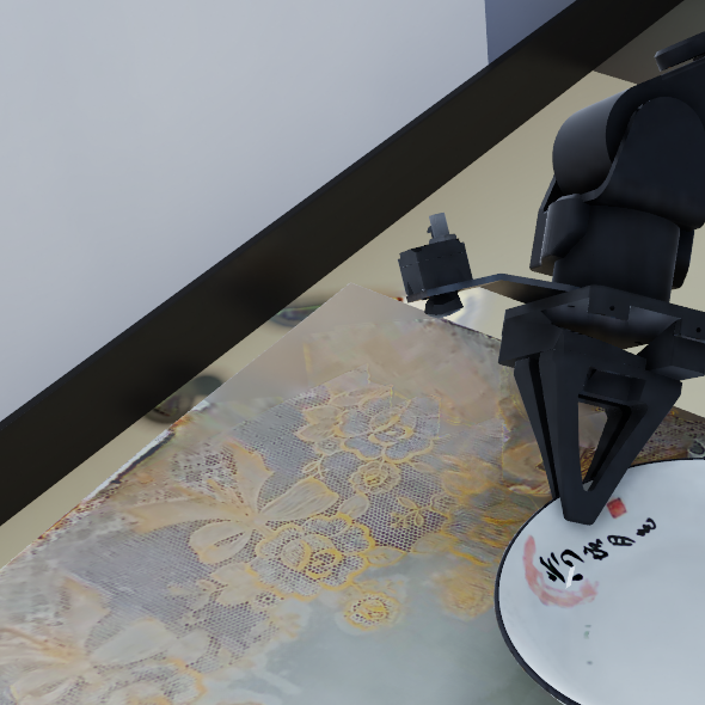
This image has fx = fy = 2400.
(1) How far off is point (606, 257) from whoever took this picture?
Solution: Approx. 1.116 meters.
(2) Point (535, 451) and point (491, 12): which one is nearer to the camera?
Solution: Point (535, 451).
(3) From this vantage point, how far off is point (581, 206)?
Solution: Approx. 1.123 meters.
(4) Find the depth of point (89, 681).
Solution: Approx. 1.124 meters.
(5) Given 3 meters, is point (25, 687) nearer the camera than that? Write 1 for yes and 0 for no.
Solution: 1
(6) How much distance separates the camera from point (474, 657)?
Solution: Approx. 1.115 meters.
